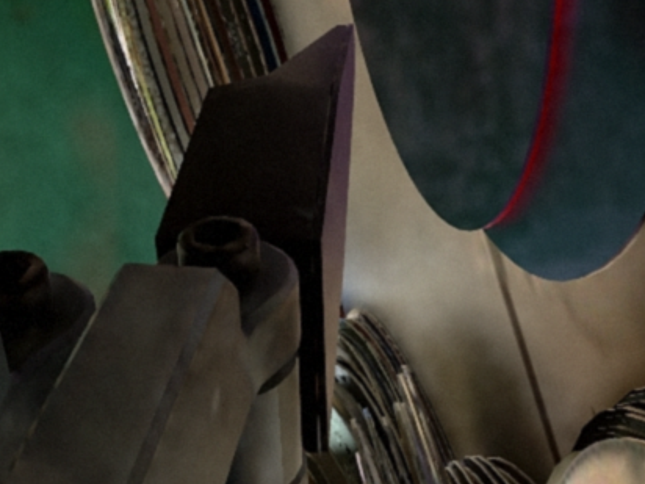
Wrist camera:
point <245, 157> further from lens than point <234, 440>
Yes
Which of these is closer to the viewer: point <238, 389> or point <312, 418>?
Point <238, 389>
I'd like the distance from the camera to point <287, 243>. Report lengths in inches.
3.1 inches
